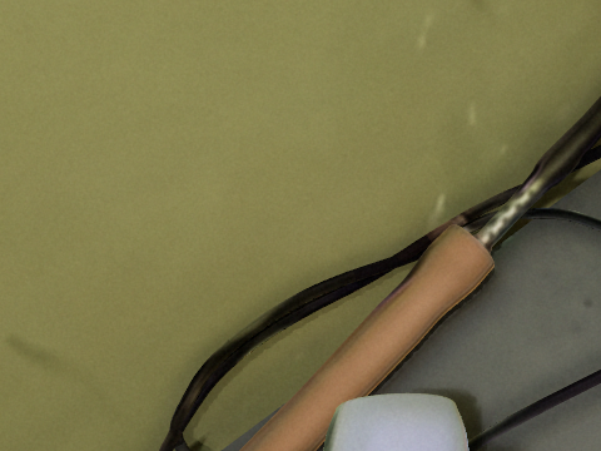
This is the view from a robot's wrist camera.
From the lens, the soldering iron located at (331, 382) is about thirty-one centimetres away.
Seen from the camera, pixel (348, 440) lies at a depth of twenty-one centimetres.
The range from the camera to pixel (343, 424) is twenty-one centimetres.
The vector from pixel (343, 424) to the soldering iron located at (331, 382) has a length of ten centimetres.
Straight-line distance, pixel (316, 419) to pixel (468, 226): nine centimetres.
